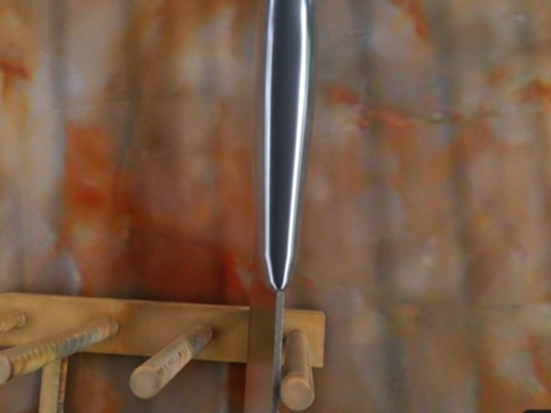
Is it the spot at pixel (x=86, y=330) or the wooden rack @ (x=179, y=329) that's closer to the camera?
spot at pixel (x=86, y=330)
How far is the spot at pixel (x=540, y=46) from where the picture was taken, in millimetres?
265
what is distance of the spot at pixel (x=52, y=147) to the camera
Answer in millimetres.
269
Camera distance of the spot at pixel (x=378, y=256), in millimetres?
258
Estimate the camera's range to the spot at pixel (x=128, y=16). Answer in millimetres.
275
Checking: how far is the spot at pixel (x=445, y=359) from my camera right now, in millimetres?
252
Give me the depth of the spot at pixel (x=438, y=69). Answer in millimetres.
266
